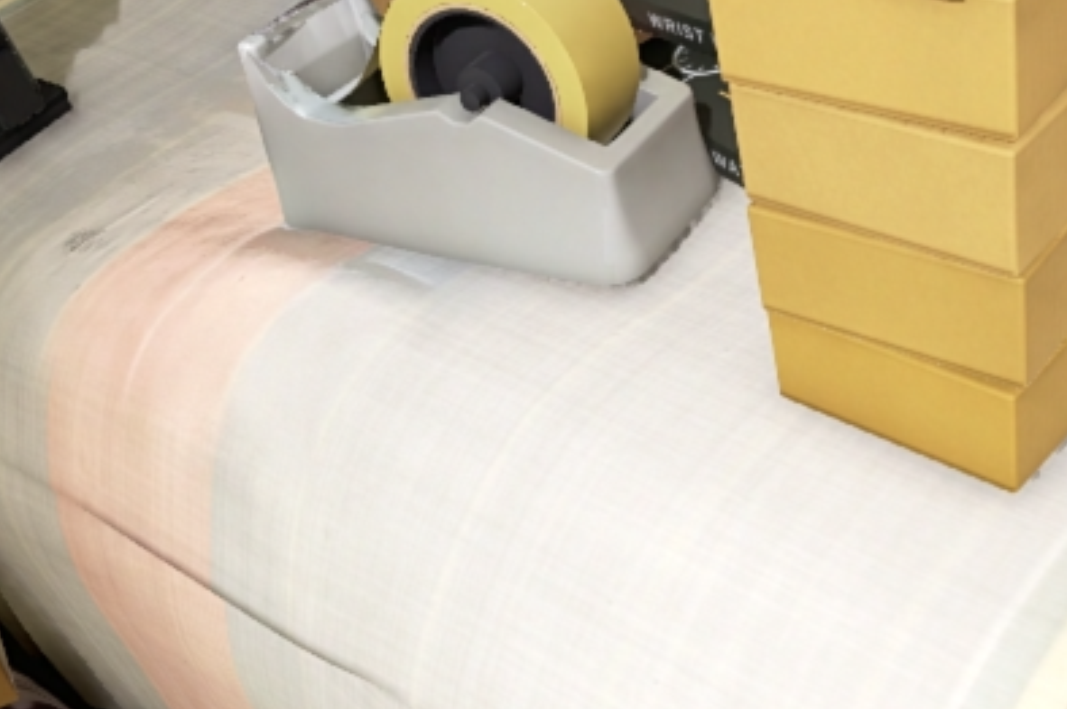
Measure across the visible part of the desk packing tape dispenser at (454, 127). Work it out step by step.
True size ≈ 21.7 cm
Edges: (249, 87), (717, 180)
Size in the image = sqrt((717 - 249)^2 + (180 - 87)^2) = 477 px
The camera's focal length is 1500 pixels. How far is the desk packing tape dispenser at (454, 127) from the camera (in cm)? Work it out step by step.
Distance = focal length * true size / size in the image = 1500 * 21.7 / 477 = 68.2 cm
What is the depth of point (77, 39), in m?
0.985
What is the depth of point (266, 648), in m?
0.693
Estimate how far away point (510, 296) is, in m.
0.655
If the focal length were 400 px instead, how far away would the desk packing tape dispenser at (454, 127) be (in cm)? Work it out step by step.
Distance = focal length * true size / size in the image = 400 * 21.7 / 477 = 18.2 cm
